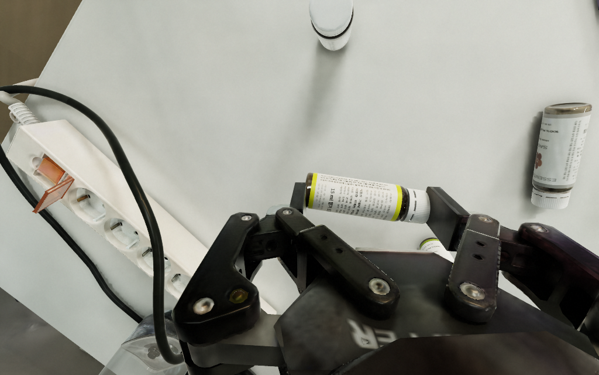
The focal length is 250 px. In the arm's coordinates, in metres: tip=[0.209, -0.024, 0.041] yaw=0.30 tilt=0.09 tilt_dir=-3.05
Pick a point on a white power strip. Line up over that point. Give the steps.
White power strip: pixel (37, 145)
Going straight down, the gripper lands at: (361, 189)
Gap right in the image ≈ -0.288 m
Gap up in the image ≈ 0.016 m
Image right, in the arm's axes = (cos(yaw), sin(yaw)) = (cos(0.30), sin(0.30)) = (0.955, 0.296)
Image up, in the arm's axes = (-sin(yaw), cos(yaw)) = (-0.296, 0.955)
Move = gap right × image right + gap up × image up = -0.288 × (0.955, 0.296) + 0.016 × (-0.296, 0.955) = (-0.280, -0.070) m
New position = tip + move = (0.209, -0.024) + (-0.280, -0.070) = (-0.071, -0.094) m
Length of the move = √((-0.280)² + (-0.070)²) = 0.289 m
Lined up before the move (within 0.02 m)? 0.289 ≥ 0.02, so no
